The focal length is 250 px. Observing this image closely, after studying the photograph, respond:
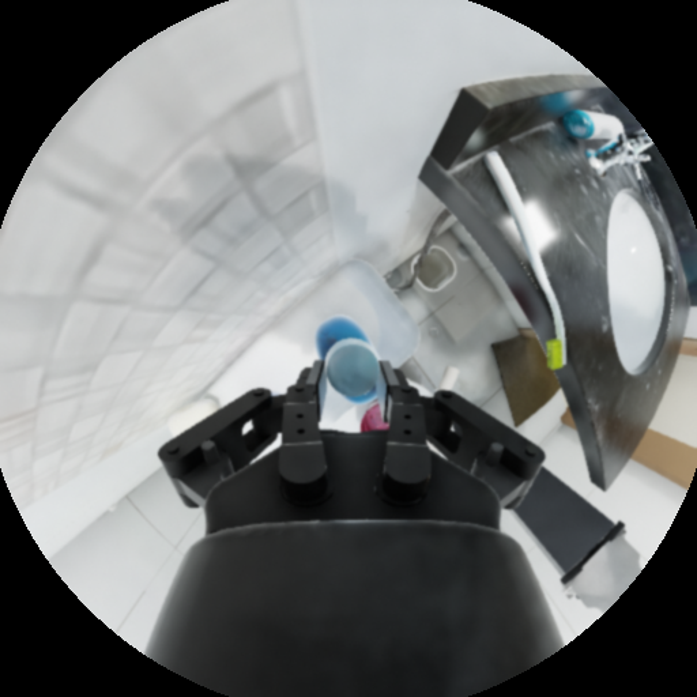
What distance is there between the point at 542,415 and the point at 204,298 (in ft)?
4.982

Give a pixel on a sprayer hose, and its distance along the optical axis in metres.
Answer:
(424, 252), 0.558 metres

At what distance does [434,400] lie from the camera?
4.20 inches

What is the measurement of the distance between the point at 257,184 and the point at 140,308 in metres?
0.074

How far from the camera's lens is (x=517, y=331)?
3.351 ft

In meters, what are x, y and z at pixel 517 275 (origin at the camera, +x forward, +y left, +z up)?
(0.173, -0.141, 0.061)

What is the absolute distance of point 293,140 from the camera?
0.070 m

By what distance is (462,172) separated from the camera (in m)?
0.152

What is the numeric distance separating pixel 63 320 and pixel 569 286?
32.1cm

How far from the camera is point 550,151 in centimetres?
14.6

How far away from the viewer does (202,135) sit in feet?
0.142

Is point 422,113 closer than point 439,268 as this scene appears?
Yes

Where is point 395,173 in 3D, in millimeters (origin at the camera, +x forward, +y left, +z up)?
(153, -34, 128)

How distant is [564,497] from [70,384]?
0.778 meters

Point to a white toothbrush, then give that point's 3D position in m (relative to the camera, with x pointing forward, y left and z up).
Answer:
[527,236], at (0.147, -0.137, 0.086)

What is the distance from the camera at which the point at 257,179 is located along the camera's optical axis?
7.8 cm

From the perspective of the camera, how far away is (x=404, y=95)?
72 mm

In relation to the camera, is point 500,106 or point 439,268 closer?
point 500,106

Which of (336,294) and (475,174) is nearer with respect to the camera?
(475,174)
